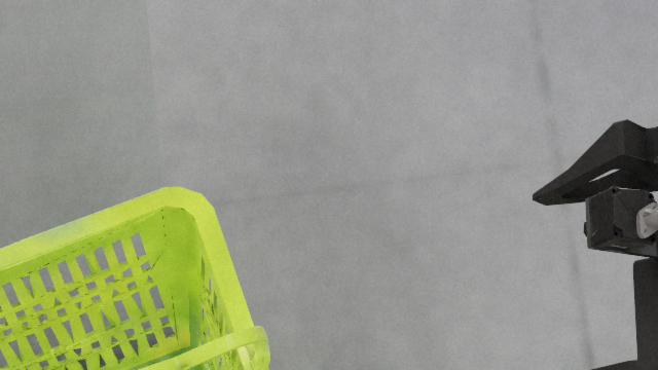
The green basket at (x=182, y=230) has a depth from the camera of 158 cm.
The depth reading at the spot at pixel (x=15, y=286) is 158 cm.
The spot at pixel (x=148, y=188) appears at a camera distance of 177 cm.
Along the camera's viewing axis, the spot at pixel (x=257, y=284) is 174 cm out.
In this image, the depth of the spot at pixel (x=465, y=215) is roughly 175 cm.
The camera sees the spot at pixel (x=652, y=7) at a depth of 180 cm.
